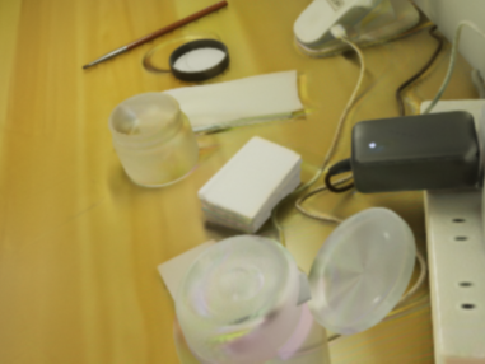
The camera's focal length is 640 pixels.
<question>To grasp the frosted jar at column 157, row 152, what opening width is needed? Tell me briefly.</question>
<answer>About 5.3 cm across.</answer>
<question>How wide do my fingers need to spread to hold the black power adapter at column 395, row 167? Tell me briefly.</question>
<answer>Looks like 4.4 cm.</answer>
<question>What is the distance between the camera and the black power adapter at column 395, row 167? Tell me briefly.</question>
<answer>The camera is 35.0 cm from the black power adapter at column 395, row 167.</answer>
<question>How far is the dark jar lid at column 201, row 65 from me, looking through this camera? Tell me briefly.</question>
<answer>It's about 54.5 cm away.</answer>
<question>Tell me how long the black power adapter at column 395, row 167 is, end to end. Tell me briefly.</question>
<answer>Maybe 7.0 cm.</answer>
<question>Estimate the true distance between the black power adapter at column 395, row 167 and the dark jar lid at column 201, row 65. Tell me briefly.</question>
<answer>They're about 24.7 cm apart.</answer>
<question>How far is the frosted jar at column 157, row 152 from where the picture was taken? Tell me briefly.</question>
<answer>Somewhere near 42.1 cm.</answer>
